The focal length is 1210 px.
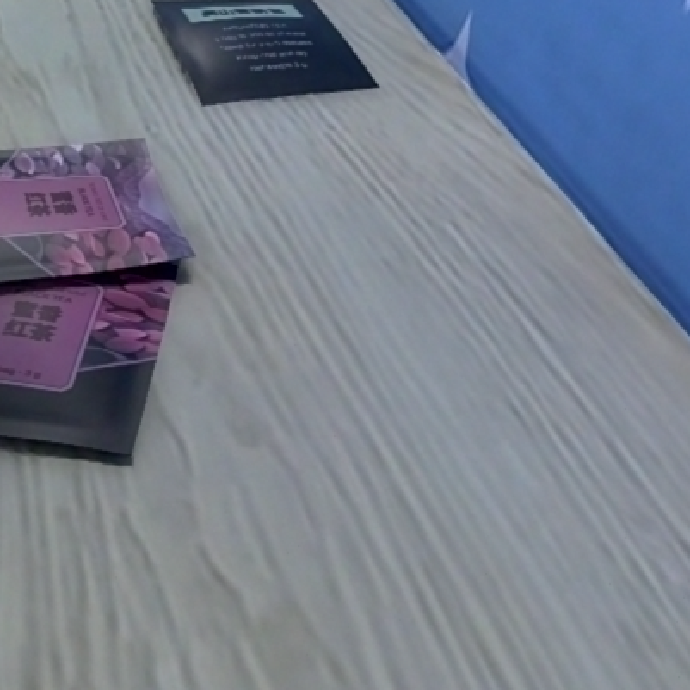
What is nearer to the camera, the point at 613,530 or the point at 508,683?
the point at 508,683

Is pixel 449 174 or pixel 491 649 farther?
pixel 449 174

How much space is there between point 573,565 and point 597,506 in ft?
0.078

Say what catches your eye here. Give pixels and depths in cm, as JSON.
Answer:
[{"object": "green label black packet", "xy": [224, 38], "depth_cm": 51.6}, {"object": "pink label black packet", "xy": [73, 184], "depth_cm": 41.8}]

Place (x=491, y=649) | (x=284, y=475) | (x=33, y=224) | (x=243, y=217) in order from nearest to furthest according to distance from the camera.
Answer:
(x=491, y=649)
(x=284, y=475)
(x=33, y=224)
(x=243, y=217)

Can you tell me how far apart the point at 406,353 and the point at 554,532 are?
7.7cm

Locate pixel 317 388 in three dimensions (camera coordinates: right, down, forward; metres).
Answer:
(-0.009, 0.013, 0.372)

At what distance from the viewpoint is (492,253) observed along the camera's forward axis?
0.436 metres

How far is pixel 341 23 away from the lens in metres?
0.555

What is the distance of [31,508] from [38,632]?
38 mm

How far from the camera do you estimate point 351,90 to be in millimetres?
508

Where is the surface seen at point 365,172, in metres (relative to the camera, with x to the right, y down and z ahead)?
(0.008, -0.066, 0.464)

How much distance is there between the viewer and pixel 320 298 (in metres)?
0.404

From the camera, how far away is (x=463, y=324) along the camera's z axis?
404 mm

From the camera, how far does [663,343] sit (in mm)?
411

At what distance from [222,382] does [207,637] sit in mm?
89

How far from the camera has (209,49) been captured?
1.671ft

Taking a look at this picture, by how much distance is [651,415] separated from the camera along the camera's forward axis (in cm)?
38.4
